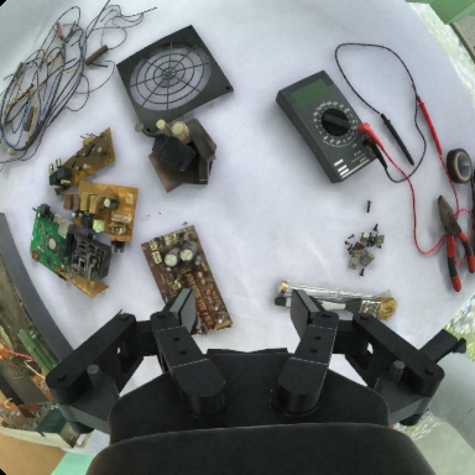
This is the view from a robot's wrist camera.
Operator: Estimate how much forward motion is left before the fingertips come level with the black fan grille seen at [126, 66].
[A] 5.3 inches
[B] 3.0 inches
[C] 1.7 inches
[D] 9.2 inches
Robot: A
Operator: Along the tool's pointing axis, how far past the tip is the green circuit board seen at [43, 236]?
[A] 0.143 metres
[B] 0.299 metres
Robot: A
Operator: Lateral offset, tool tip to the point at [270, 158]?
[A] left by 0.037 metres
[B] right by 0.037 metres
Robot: B
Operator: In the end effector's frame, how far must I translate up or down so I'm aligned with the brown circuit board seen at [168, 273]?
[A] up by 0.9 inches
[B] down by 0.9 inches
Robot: B
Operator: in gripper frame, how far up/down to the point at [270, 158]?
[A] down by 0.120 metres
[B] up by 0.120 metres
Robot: B
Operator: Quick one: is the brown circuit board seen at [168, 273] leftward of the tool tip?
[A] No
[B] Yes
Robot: B
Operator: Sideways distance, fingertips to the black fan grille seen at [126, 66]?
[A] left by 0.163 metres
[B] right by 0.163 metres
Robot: A
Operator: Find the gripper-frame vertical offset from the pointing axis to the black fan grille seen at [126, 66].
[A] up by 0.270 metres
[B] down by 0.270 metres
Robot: A
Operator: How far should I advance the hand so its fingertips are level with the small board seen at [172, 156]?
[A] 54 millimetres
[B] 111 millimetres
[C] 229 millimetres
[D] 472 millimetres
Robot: B
